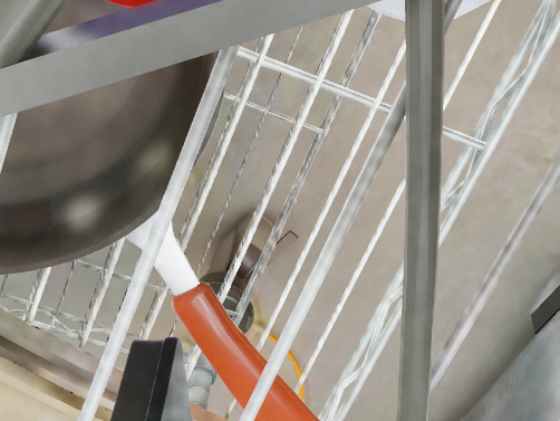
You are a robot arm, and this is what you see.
How far is the wire rack at (x=238, y=289) to the surface at (x=307, y=213) in meters? -> 0.16 m
Does the camera see the wire rack at (x=238, y=289) at a greater distance than the surface at (x=215, y=40)? -> Yes
Estimate the camera's range to the surface at (x=520, y=185). Report lengths in meters. -> 1.31 m
I'm wondering how far the gray clothes hanger at (x=6, y=64) is from the surface at (x=215, y=40). Report lengths in meters. -> 0.03 m
camera to the gray clothes hanger at (x=6, y=64) distance pls
Report lengths in meters. -> 0.16 m
I'd like the distance from the camera to the surface at (x=307, y=213). Report lengths in meters. -> 1.36 m
Estimate how far from the lens the surface at (x=78, y=364) is. Report lengths in meters. -> 0.58 m
